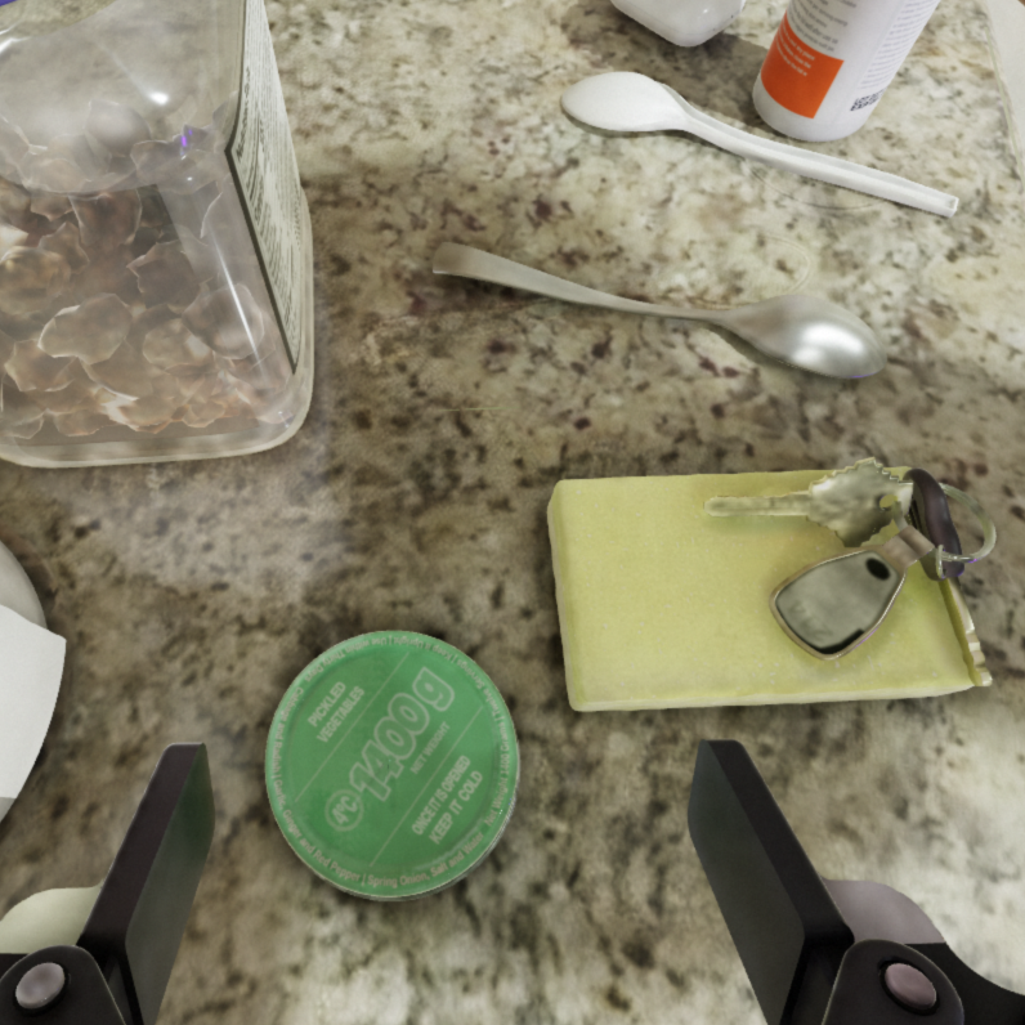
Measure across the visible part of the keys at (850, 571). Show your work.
Actual size: about 5.7 cm
Endpoints: (836, 659), (869, 458)
Apparent size = sqrt((869 - 836)^2 + (659 - 458)^2) = 204 px
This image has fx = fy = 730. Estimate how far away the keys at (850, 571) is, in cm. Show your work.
Distance = focal length * actual size / apparent size = 730 * 5.7 / 204 = 20.4 cm
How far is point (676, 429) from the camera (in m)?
0.26
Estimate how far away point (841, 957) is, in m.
0.09
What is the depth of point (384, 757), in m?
0.20
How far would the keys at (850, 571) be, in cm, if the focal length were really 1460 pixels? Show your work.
Distance = focal length * actual size / apparent size = 1460 * 5.7 / 204 = 40.8 cm
